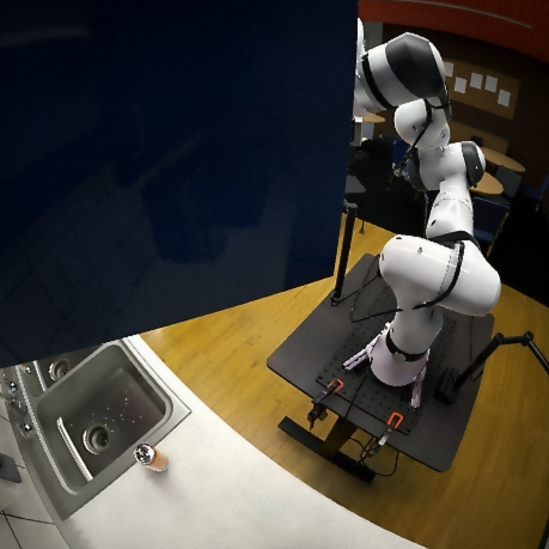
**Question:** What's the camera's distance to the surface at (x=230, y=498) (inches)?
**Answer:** The surface at (x=230, y=498) sits 21.1 inches from the camera.

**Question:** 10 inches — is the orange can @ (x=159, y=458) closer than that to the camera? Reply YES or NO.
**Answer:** NO

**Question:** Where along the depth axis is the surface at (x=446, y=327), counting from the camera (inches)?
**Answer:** The range from the camera to the surface at (x=446, y=327) is 32.1 inches.

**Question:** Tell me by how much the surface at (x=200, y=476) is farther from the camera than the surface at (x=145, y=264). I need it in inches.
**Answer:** Relative to the camera, the surface at (x=200, y=476) is deeper than the surface at (x=145, y=264) by 15.2 inches.

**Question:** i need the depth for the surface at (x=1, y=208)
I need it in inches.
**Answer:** Relative to the camera, the surface at (x=1, y=208) sits at a depth of 4.6 inches.

